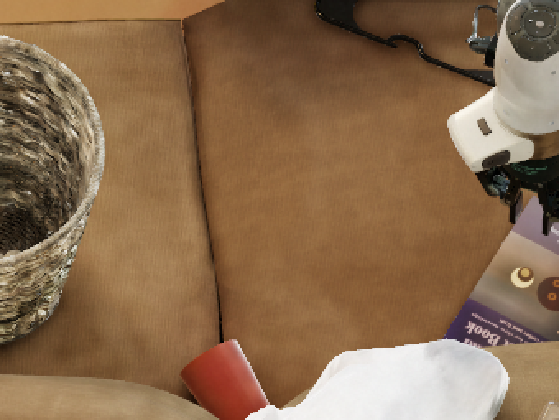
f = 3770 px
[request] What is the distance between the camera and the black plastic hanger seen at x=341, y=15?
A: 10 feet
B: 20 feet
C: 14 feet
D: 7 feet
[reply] C
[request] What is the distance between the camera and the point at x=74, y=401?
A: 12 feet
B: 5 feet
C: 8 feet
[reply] A
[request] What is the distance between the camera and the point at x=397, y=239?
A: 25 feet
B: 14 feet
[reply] B
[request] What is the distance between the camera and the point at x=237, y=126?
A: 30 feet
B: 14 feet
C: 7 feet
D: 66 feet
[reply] B
